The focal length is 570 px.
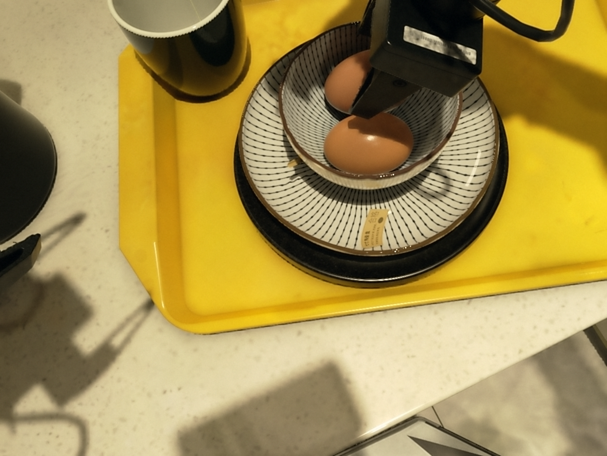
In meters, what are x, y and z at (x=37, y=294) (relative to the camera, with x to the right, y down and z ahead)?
(-0.203, 0.051, 0.433)

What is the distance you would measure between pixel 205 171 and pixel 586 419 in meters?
1.02

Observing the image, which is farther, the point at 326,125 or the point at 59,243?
the point at 59,243

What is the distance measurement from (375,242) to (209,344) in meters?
0.14

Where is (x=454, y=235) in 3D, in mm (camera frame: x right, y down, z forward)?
(105, 5, 394)

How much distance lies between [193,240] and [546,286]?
0.25 metres

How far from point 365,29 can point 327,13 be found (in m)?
0.14

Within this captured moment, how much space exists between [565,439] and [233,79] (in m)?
1.03

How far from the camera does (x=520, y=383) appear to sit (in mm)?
1160

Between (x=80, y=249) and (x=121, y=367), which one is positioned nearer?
(x=121, y=367)

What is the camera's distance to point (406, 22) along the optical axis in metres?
0.26

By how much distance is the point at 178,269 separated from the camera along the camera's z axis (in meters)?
0.42

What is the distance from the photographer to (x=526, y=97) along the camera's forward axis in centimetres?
43.8

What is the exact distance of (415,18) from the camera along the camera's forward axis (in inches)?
10.24

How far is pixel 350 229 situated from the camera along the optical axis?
1.281 feet

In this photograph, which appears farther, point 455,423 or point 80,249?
point 455,423

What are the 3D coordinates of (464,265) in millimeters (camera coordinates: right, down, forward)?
(114, 26, 399)

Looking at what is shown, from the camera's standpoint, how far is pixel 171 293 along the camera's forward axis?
40.8cm

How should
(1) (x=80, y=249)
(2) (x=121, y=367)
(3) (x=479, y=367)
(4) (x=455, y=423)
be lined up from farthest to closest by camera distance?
1. (4) (x=455, y=423)
2. (1) (x=80, y=249)
3. (2) (x=121, y=367)
4. (3) (x=479, y=367)

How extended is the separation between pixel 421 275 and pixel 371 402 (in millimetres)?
91

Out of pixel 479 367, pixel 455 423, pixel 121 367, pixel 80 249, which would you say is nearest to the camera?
pixel 479 367

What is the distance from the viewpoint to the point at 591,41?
17.66 inches

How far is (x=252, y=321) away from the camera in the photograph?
39.1 centimetres
